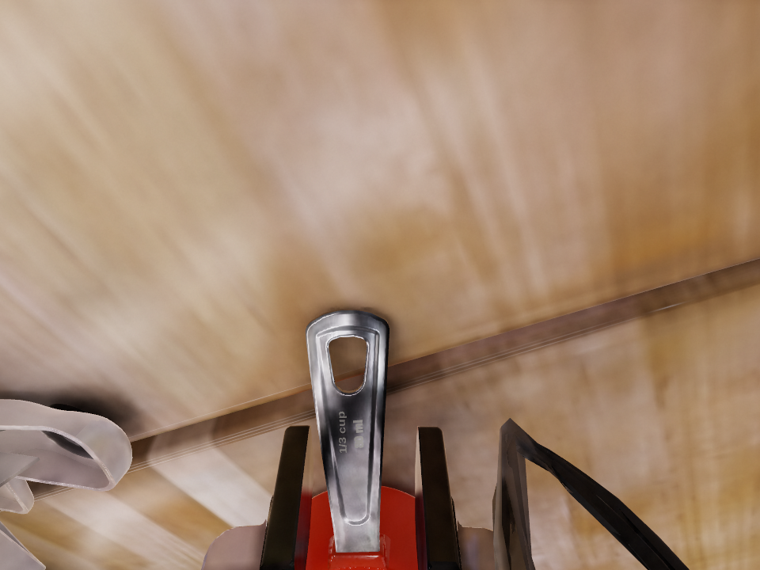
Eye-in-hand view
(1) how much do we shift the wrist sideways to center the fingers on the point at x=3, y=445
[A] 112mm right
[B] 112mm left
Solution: [B]
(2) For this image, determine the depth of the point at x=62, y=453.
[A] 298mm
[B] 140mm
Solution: [B]
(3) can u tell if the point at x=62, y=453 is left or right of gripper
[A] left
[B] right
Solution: [A]
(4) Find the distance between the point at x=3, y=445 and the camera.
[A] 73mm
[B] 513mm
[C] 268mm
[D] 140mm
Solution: [D]
